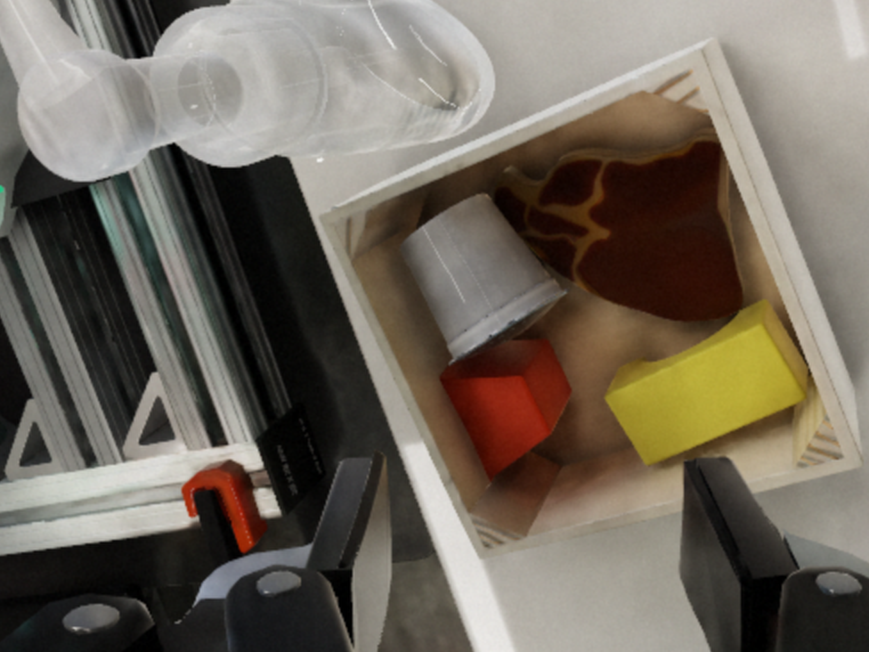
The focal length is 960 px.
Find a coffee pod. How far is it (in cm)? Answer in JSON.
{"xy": [474, 236], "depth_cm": 32.5}
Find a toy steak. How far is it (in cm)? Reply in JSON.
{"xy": [590, 211], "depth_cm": 33.7}
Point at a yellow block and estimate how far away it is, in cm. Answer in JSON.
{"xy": [714, 389], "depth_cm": 32.1}
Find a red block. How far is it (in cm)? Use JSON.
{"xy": [517, 378], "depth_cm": 33.1}
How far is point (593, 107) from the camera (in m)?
0.277
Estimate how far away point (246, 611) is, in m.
0.103
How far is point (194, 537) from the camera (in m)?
0.502
